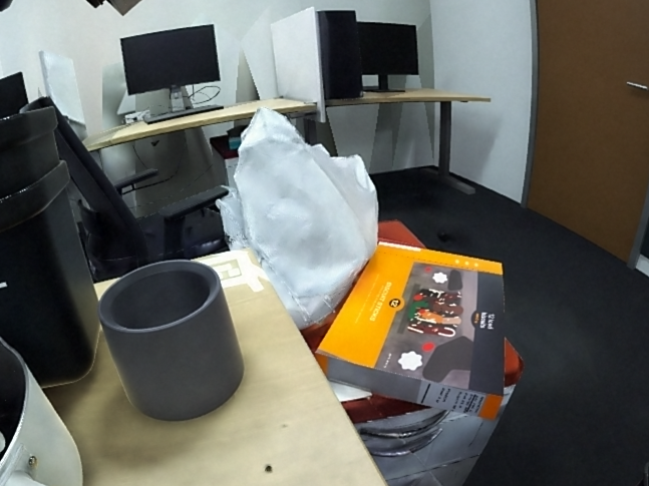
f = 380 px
Is the camera closer to the orange rectangular box at pixel (407, 317) than to the grey cup at pixel (160, 328)? Reply YES or NO.
NO.
Say the depth of the white plastic bag at pixel (312, 219).
~58.7 centimeters.
What is the true 3D distance from the orange rectangular box at pixel (407, 317) to the grey cup at pixel (160, 328)?
~42.3 centimeters.
How far is the spot at (321, 326) from where the picture was taken?
~60.4 centimeters.
camera distance: the spot at (131, 249) less than the spot at (136, 174)? Reply YES or NO.
YES.
